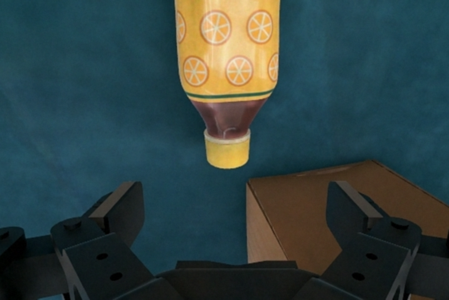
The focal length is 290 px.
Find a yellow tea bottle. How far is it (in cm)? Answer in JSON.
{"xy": [214, 34], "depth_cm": 14.8}
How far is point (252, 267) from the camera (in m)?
0.074
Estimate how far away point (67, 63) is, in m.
0.192
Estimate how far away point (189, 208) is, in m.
0.258
